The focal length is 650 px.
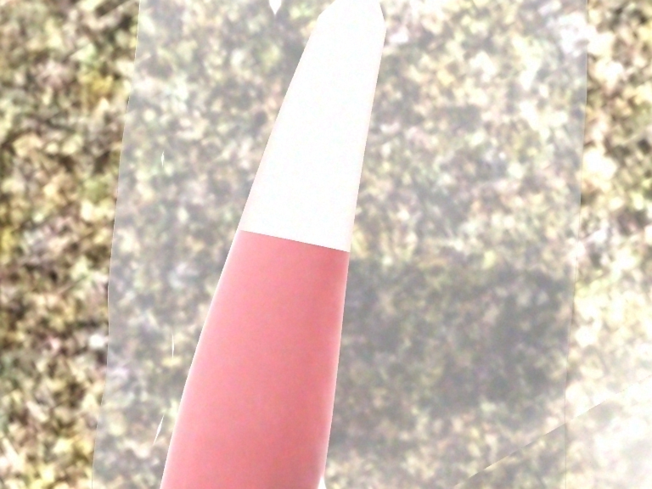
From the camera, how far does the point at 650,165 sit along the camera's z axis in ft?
0.409

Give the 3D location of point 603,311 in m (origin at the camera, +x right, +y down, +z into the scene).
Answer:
(0.053, 0.013, 0.126)

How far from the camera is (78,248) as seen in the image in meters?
0.128

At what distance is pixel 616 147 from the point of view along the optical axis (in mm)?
125

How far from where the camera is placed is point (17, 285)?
128mm

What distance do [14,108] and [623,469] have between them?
0.450 ft

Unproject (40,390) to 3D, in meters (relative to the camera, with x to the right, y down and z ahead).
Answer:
(-0.056, 0.029, 0.129)

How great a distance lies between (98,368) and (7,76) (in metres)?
0.059

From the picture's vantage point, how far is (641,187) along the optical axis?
0.409 feet

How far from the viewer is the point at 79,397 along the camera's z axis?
5.06 inches

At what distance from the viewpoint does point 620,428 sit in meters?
0.126

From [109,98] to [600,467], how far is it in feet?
0.390

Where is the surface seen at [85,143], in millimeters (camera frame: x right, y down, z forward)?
(-47, -20, 127)

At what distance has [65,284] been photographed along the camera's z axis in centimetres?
12.8

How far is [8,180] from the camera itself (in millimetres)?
127
